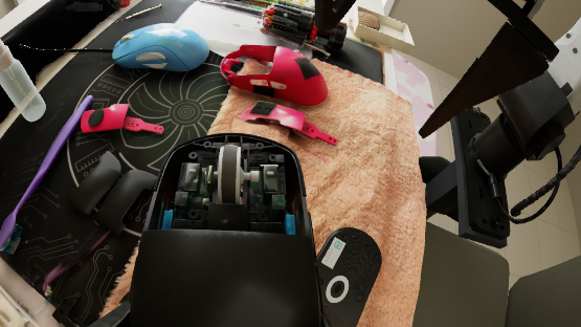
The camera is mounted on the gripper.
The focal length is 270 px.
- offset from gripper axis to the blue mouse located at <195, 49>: 0.06 meters left, then 0.10 meters up
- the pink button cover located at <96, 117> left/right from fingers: 0.14 meters left
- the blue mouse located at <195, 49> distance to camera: 0.28 meters
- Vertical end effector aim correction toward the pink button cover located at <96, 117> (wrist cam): up
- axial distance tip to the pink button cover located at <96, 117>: 0.16 meters
